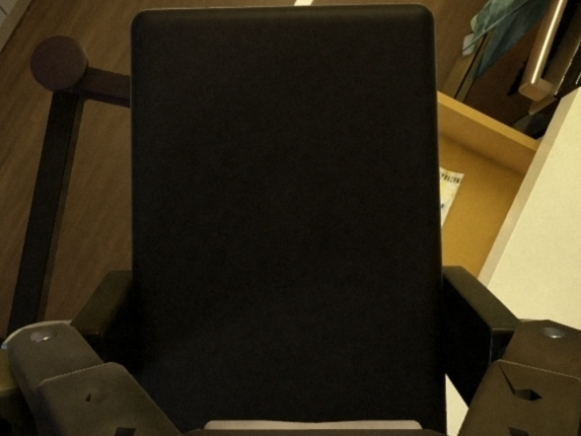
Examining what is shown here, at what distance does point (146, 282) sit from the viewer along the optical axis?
0.126 metres

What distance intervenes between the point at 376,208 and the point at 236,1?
1.620 metres

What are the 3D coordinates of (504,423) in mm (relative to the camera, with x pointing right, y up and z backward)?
(25, -24, -65)

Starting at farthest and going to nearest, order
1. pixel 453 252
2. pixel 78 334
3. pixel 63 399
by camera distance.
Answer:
1. pixel 453 252
2. pixel 78 334
3. pixel 63 399

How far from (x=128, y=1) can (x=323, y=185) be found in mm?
1653

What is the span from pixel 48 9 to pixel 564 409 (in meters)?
1.777

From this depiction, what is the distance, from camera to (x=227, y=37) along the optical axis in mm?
131

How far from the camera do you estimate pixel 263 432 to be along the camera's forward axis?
70 mm

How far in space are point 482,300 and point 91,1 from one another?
1.711 metres

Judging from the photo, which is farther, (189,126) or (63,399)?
(189,126)

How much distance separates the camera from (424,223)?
0.130 meters

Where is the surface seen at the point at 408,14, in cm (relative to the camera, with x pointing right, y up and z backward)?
(2.8, 4.8, -13.3)

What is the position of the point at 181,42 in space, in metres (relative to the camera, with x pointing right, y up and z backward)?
(-0.026, 0.042, -0.130)

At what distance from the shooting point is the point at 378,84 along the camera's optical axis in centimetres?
13.2

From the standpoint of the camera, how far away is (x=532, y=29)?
0.993 m

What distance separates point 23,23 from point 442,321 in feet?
5.685

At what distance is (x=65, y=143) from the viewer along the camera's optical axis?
424 mm

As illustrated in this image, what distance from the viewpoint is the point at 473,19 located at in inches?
41.99

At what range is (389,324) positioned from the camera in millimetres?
128

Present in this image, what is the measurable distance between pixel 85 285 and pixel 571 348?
4.935 feet

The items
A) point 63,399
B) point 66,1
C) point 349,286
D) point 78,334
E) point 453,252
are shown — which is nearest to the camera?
point 63,399

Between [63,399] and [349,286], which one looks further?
[349,286]

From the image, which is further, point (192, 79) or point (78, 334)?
point (192, 79)
